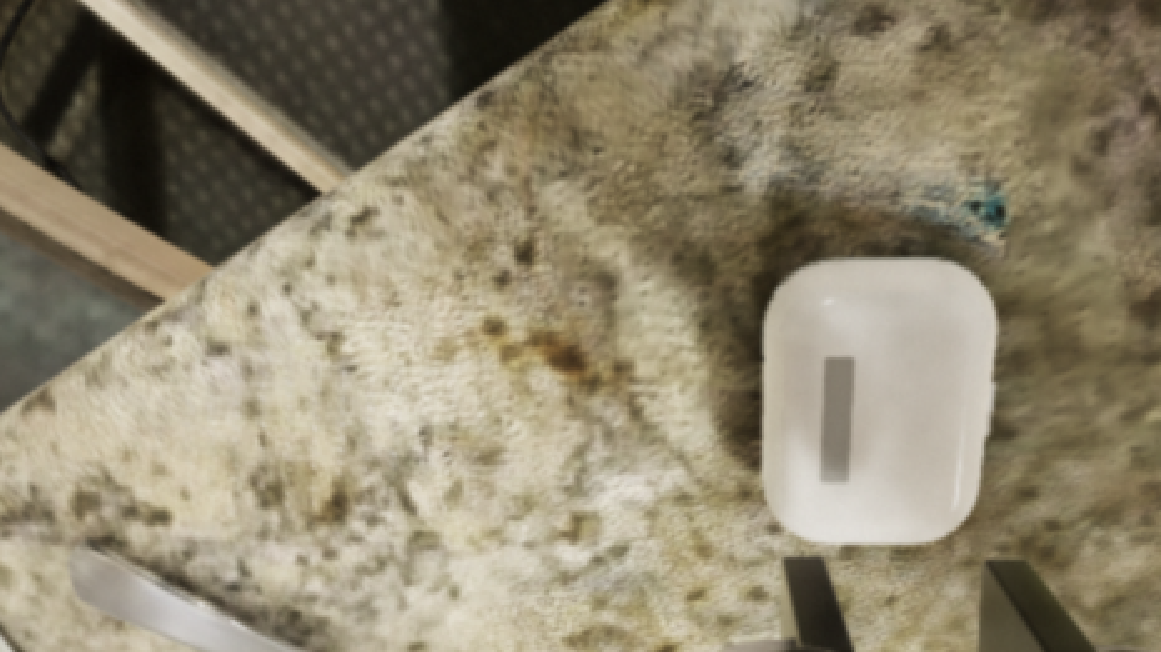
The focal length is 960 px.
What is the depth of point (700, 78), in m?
0.18
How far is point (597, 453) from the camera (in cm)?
21.2
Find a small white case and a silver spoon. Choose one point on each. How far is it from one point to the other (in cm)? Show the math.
Small white case: at (852, 395), depth ≈ 18.1 cm
Silver spoon: at (203, 625), depth ≈ 22.5 cm
Gap across the image ≈ 15.4 cm
Depth gap = 22.5 - 18.1 = 4.4 cm
Straight-line distance = √(gap across the image² + depth gap²) = √(15.4² + 4.4²) = 16.0 cm
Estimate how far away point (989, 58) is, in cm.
17.6
